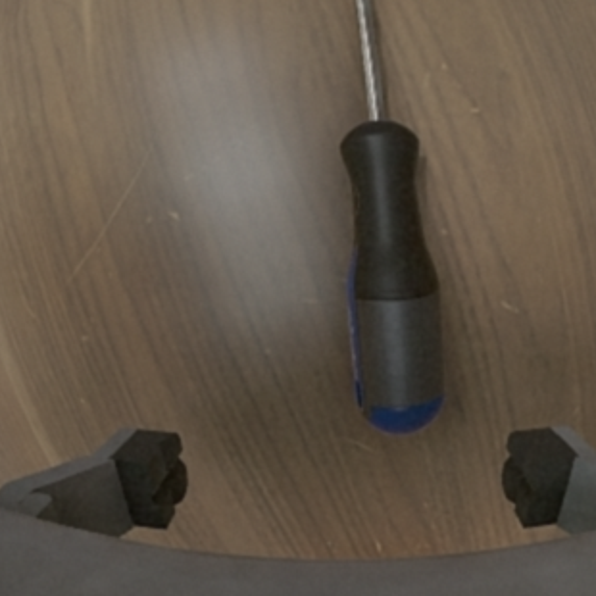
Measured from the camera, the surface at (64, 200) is 17.1 cm away.
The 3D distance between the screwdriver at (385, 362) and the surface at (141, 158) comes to 13.0 cm.
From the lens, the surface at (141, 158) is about 16.4 cm away.
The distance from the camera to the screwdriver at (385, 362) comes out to 13.2 cm.
